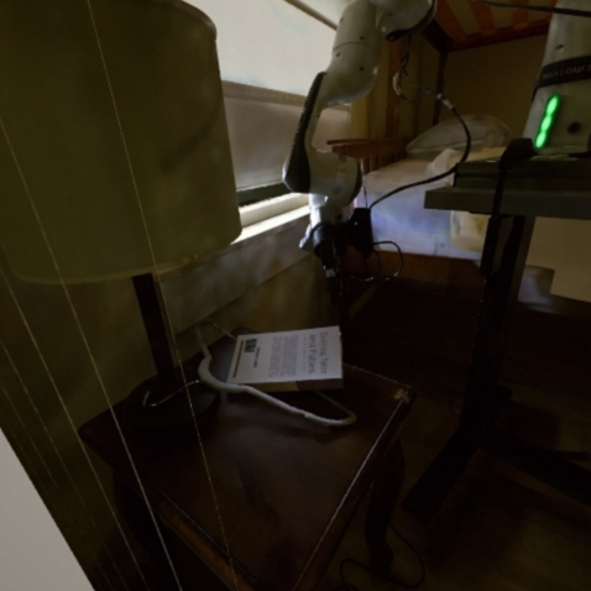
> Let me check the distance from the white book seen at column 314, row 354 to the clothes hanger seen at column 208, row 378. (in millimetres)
183
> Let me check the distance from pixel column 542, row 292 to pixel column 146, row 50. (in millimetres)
1109
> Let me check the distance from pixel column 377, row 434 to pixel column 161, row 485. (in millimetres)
292
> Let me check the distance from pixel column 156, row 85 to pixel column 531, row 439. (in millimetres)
1325
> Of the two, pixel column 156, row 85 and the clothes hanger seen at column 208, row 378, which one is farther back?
clothes hanger seen at column 208, row 378
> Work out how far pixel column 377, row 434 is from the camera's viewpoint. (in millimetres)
463
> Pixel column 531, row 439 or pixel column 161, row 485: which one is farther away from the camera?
pixel column 531, row 439
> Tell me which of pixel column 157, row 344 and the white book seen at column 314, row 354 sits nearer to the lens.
pixel column 157, row 344
